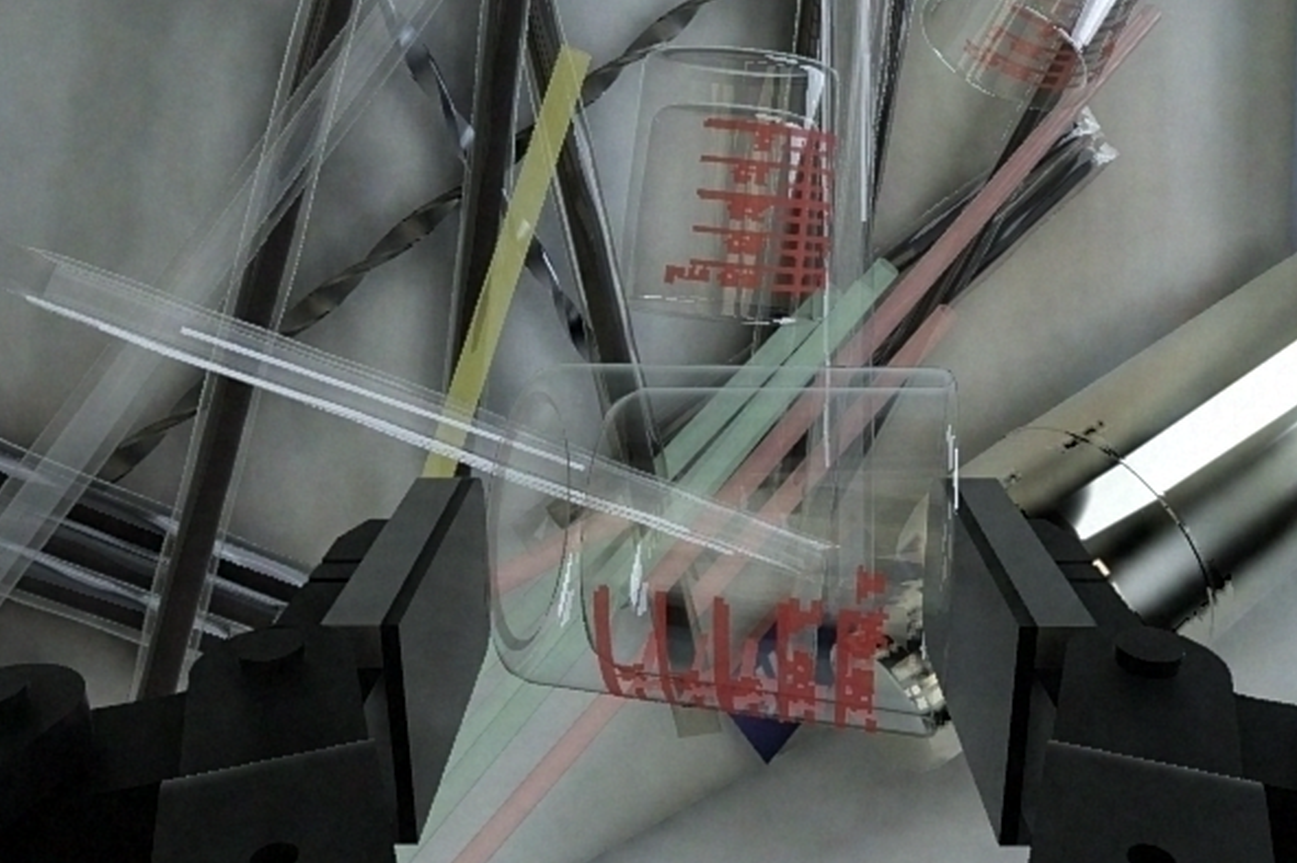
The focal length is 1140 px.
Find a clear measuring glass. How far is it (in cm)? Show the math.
Location: (846, 515)
Edges: (484, 536), (957, 554)
Apparent size = sqrt((957 - 484)**2 + (554 - 536)**2) = 473 px
Physical size ~ 5.1 cm
Depth = focal length * physical size / apparent size = 1140 * 5.1 / 473 = 12.3 cm
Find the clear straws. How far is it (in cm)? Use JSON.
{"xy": [174, 325], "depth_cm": 18.0}
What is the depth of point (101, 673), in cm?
21.3
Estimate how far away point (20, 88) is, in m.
0.19
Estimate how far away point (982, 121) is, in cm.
30.0
